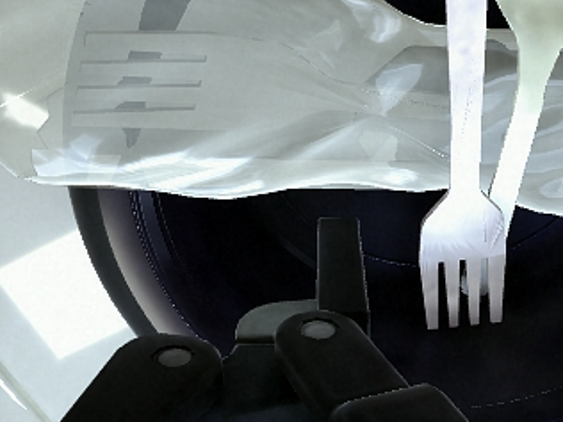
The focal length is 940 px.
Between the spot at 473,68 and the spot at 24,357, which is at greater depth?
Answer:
the spot at 24,357
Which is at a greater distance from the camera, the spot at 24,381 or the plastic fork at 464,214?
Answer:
the spot at 24,381
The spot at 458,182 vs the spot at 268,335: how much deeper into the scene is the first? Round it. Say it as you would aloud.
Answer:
twelve centimetres
